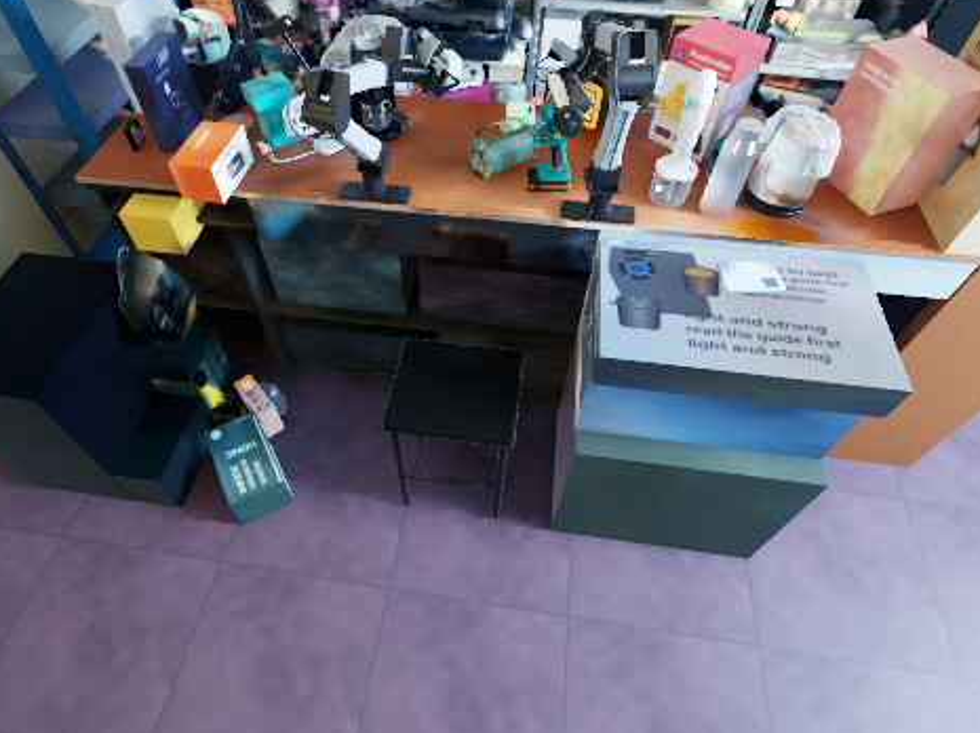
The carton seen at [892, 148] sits 1.48 m from the camera.
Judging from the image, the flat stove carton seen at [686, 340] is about 0.70 m long.
